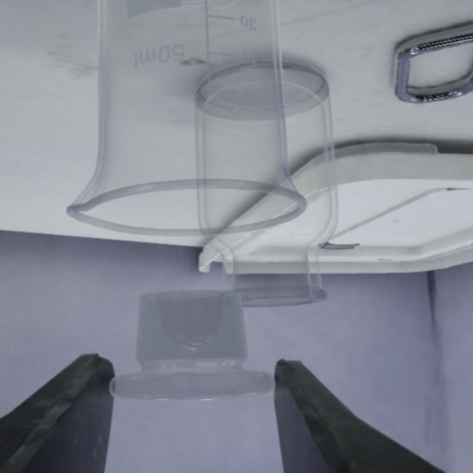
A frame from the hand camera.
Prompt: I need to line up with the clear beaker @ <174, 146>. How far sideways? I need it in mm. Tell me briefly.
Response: About 3 mm to the left.

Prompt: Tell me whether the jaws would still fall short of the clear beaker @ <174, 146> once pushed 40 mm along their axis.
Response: nope

